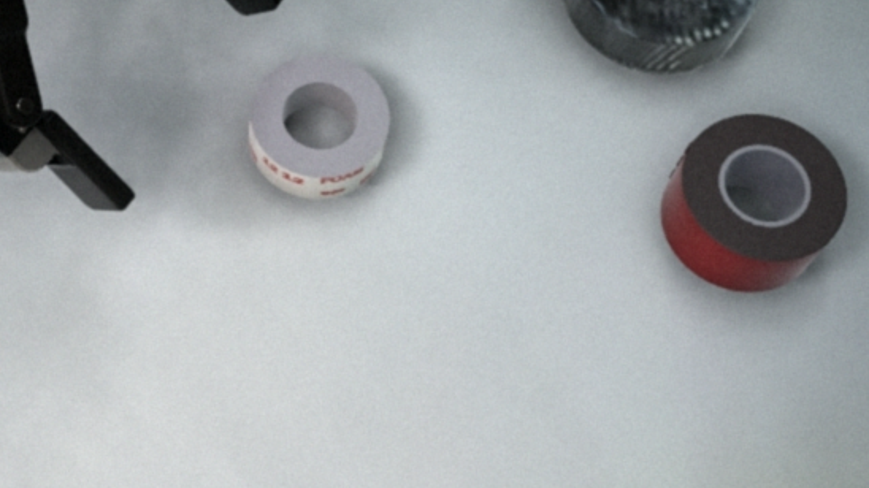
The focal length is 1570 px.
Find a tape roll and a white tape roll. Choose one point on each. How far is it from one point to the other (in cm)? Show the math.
Tape roll: at (787, 247), depth ≈ 49.2 cm
White tape roll: at (305, 89), depth ≈ 52.4 cm
Offset across the image ≈ 15.9 cm
Depth offset = 52.4 − 49.2 = 3.2 cm
Distance = √(offset across the image² + depth offset²) = √(15.9² + 3.2²) = 16.2 cm
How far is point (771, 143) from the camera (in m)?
0.506
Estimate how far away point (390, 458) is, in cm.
49.3
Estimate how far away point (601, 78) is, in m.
0.545
